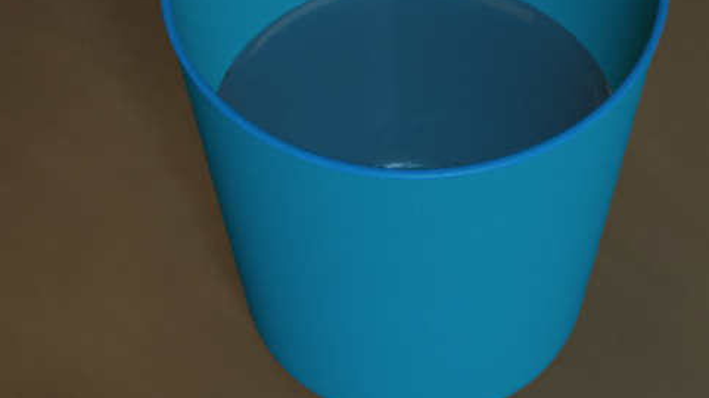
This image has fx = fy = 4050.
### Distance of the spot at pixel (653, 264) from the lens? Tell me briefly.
Close to 68.2 cm.

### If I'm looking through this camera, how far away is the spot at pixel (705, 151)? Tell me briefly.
The camera is 69.7 cm from the spot at pixel (705, 151).

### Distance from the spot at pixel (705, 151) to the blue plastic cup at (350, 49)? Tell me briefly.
About 7.6 cm, straight-line.

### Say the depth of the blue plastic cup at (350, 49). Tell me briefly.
It's about 65.4 cm away.

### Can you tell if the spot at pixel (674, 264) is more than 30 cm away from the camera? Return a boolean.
true

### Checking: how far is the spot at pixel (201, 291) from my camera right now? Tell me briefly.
Somewhere near 68.0 cm.

